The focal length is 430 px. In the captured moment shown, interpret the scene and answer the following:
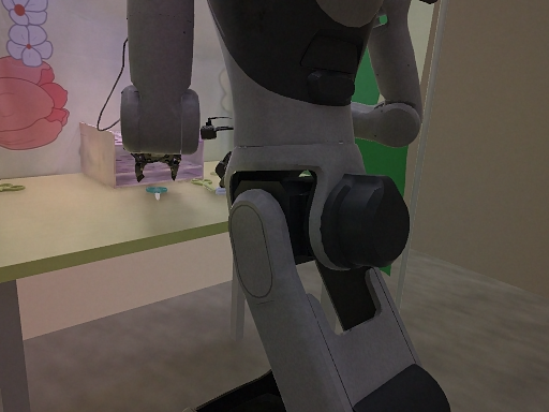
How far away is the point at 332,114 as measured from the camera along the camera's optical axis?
0.711 m

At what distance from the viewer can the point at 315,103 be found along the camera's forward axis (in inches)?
27.20

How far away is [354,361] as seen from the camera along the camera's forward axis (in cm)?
68.1

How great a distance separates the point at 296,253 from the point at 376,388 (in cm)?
24.8

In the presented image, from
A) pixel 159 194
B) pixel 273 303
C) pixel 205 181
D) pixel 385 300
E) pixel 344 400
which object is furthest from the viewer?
pixel 205 181

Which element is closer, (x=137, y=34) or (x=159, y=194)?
(x=137, y=34)

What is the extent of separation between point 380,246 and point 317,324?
157mm

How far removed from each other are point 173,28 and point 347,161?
0.329 m

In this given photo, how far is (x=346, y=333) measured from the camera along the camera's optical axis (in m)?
0.695

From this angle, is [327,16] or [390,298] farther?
[390,298]

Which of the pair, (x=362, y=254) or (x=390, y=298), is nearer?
(x=362, y=254)

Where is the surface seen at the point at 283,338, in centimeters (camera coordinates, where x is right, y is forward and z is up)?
(1.5, 69.3, -21.3)

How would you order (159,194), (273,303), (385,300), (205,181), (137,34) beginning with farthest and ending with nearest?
1. (205,181)
2. (159,194)
3. (385,300)
4. (273,303)
5. (137,34)

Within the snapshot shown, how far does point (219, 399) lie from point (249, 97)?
76.9 cm

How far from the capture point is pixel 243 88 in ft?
2.311

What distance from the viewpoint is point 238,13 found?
0.665 metres

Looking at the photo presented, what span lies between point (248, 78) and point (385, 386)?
0.541 meters

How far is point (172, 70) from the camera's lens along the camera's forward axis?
1.941 feet

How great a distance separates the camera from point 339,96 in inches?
27.64

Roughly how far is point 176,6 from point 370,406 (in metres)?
0.636

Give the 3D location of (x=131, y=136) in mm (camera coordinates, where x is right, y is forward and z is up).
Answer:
(-202, 607, 98)

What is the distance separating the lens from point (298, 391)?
683 millimetres

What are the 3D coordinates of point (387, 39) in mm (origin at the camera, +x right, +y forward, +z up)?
(235, 895, 347)
